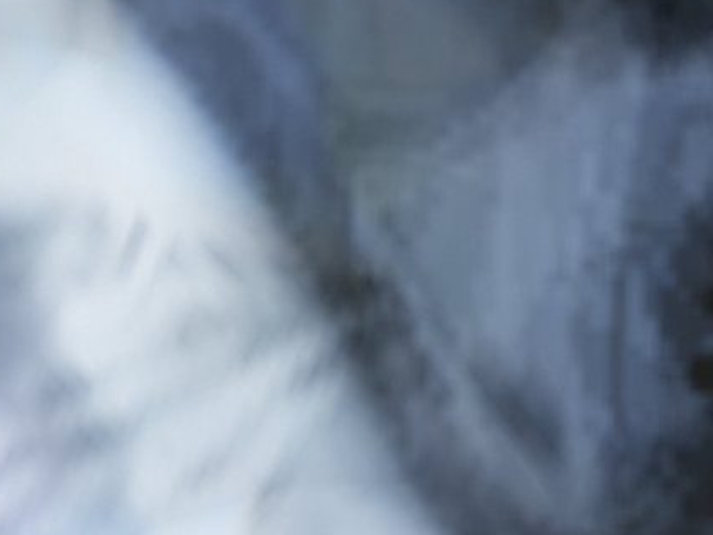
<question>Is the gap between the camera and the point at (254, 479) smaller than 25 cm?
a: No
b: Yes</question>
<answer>a: No</answer>
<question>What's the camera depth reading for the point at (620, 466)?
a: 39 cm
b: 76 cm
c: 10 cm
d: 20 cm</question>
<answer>a: 39 cm</answer>
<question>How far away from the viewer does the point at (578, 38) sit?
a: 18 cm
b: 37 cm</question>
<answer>b: 37 cm</answer>
